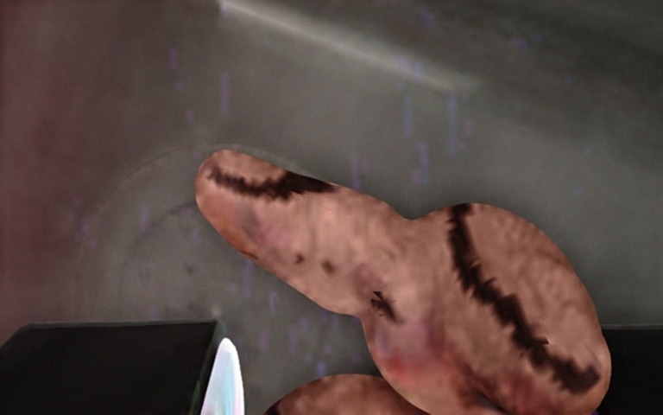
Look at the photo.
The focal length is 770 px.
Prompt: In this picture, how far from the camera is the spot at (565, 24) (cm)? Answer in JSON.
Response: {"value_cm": 12.2}

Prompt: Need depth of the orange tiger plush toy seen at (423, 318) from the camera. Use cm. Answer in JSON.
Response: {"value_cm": 9.1}

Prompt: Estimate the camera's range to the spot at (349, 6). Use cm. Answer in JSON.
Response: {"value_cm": 14.0}

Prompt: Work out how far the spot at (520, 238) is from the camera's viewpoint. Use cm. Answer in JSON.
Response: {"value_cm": 9.0}

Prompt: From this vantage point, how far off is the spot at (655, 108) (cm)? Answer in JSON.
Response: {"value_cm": 13.0}

